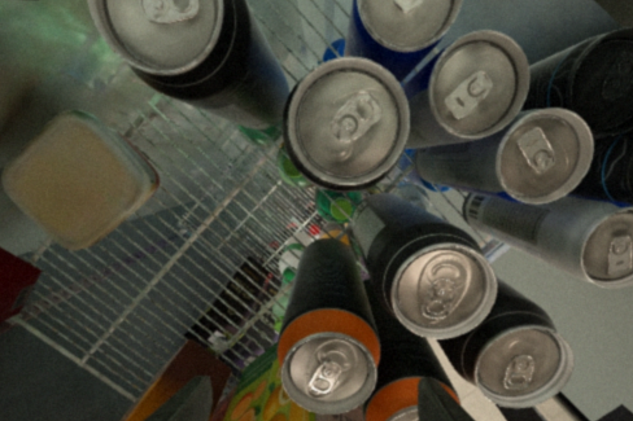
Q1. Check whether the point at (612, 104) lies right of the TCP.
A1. yep

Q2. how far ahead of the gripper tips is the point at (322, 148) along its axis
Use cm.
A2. approx. 5.3 cm

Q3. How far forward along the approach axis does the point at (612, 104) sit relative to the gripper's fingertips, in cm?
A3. approx. 8.5 cm

